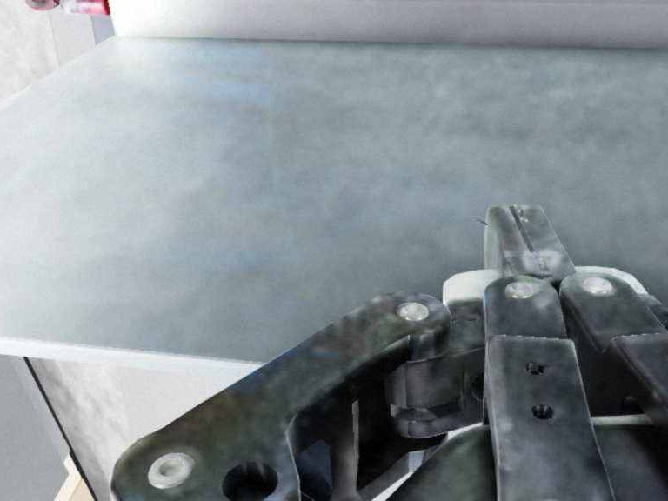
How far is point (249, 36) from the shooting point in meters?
0.376

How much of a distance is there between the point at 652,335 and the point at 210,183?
0.510ft

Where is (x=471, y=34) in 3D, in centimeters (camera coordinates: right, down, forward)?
(6.2, -9.7, 35.3)

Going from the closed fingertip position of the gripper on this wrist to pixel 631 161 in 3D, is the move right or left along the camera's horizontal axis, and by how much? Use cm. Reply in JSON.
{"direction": "right", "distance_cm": 5.2}

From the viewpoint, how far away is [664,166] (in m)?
0.235

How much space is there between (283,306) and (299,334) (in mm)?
12

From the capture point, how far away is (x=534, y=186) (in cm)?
22.6

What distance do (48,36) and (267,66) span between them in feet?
4.837

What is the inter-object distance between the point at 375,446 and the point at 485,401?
3.0 cm

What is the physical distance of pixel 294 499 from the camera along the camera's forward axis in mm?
89

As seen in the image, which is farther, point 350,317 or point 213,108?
point 213,108

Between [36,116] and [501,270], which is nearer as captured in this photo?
[501,270]

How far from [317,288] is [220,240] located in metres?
0.035

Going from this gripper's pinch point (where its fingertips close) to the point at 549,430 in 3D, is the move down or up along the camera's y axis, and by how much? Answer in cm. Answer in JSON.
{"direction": "down", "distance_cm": 2.1}

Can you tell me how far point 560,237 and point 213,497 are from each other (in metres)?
0.135

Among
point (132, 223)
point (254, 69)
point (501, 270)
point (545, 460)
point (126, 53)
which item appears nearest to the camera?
point (545, 460)

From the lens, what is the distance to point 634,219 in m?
0.207

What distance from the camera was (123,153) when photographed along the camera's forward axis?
0.851 feet

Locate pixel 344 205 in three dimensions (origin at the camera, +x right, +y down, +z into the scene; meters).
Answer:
(0.003, -0.012, 0.221)

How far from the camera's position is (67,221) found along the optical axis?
8.62 inches

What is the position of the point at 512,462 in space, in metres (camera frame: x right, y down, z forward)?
(0.019, 0.023, 0.085)

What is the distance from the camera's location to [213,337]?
0.169 meters

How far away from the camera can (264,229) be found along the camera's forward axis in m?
0.210

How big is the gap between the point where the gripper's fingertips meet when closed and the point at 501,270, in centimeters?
2.8

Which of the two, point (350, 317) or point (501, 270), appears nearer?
point (350, 317)

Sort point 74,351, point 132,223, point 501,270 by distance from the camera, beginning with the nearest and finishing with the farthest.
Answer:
point 501,270 → point 74,351 → point 132,223

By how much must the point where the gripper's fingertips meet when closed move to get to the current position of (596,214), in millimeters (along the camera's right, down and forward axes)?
(31, -9, 35)
